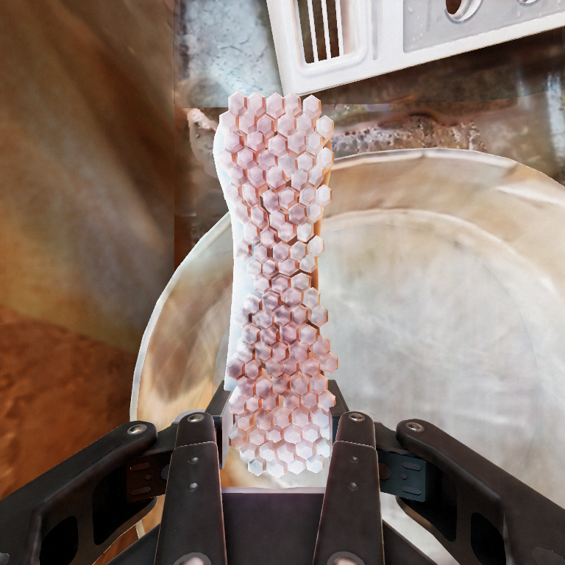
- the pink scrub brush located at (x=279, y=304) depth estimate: 115 millimetres.
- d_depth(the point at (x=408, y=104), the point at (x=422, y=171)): 97 millimetres.
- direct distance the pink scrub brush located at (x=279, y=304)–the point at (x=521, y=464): 303 millimetres.
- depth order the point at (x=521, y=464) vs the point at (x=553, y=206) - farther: The point at (x=521, y=464).
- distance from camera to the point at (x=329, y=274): 266 millimetres.
